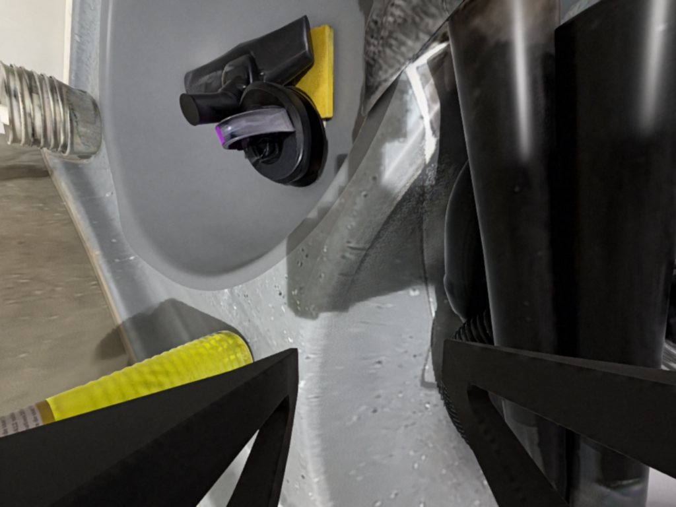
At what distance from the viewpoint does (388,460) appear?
235 millimetres

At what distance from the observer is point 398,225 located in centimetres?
17.6

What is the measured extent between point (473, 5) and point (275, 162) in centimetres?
30.4

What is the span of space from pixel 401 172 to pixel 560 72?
0.072 metres

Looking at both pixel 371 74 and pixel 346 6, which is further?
pixel 346 6

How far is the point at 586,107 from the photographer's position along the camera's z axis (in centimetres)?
7.8

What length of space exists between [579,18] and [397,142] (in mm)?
74

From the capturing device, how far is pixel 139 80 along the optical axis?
1.277 ft

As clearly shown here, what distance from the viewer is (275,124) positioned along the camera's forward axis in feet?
0.983

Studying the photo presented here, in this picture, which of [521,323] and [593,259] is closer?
[593,259]

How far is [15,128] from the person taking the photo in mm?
316

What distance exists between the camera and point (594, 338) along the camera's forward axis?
0.105 meters

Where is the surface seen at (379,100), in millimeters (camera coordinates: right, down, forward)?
(24, -90, 137)

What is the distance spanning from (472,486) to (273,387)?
33.6 centimetres

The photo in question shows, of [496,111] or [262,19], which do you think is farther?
[262,19]

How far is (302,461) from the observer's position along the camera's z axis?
19.3cm

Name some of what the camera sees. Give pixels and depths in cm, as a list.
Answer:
- black vacuum floor nozzle [272, 54]: 34.8 cm
- black vacuum tube [502, 128]: 9.1 cm
- ribbed round container [40, 81]: 32.4 cm
- black vacuum cleaner component [266, 125]: 30.0 cm
- dark grey cloth [400, 24]: 11.7 cm

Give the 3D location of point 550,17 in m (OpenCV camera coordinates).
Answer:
(0.071, -0.079, 0.078)
